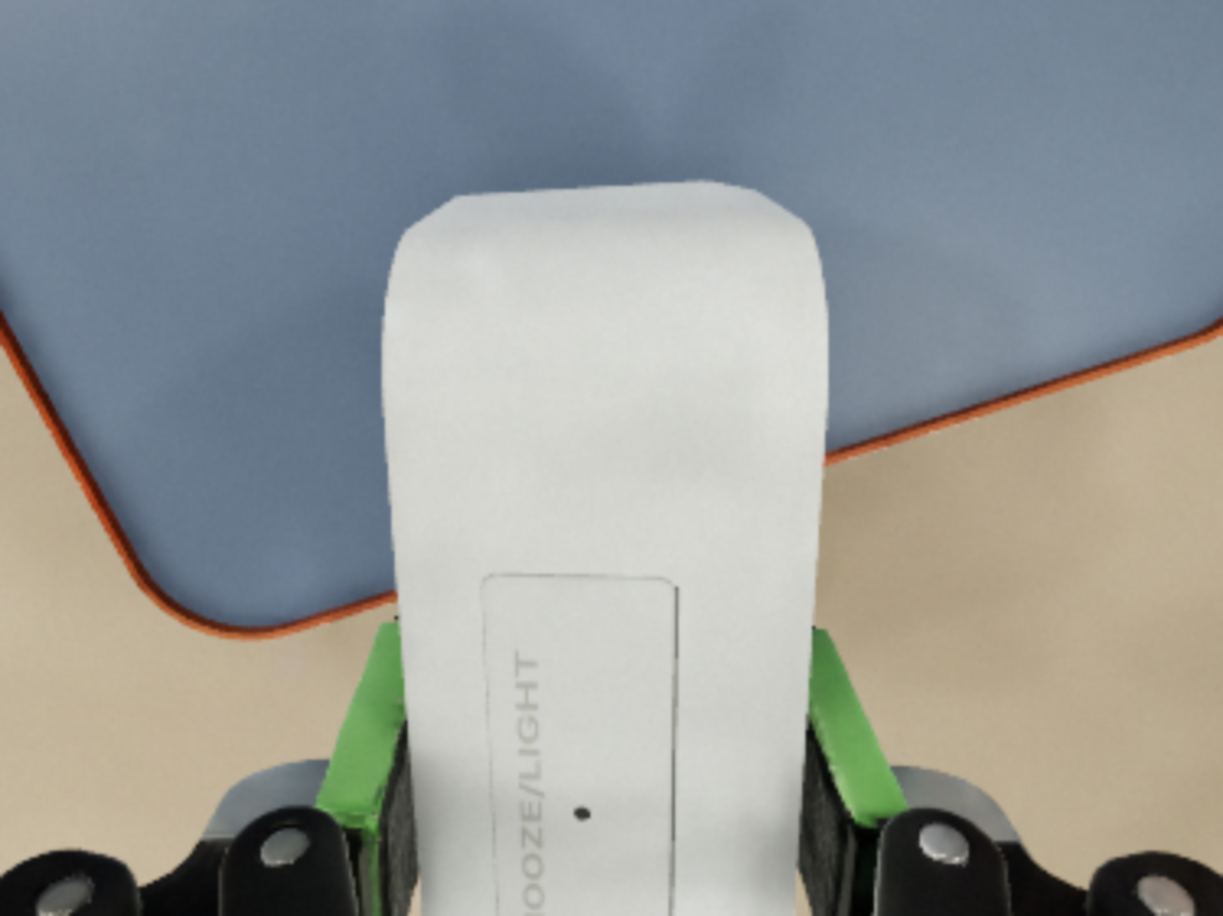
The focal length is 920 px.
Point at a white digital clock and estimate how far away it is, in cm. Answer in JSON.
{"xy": [552, 321], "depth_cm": 9.4}
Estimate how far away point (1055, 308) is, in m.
0.19
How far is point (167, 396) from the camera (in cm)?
19.7
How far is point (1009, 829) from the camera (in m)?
0.10
